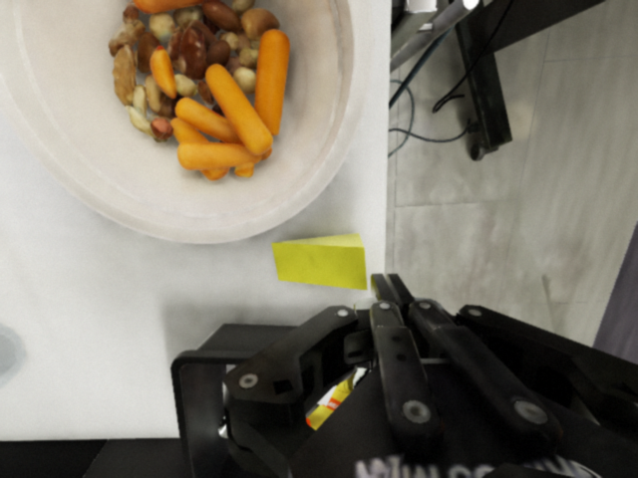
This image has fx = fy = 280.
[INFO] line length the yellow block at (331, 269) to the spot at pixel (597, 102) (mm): 1278
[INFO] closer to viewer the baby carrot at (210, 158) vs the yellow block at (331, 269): baby carrot
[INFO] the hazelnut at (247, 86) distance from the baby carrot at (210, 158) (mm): 44
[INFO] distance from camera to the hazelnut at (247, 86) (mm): 153
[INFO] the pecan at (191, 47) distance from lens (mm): 142
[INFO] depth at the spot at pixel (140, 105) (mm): 155
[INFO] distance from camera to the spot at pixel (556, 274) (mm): 1166
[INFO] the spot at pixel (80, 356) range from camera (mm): 232
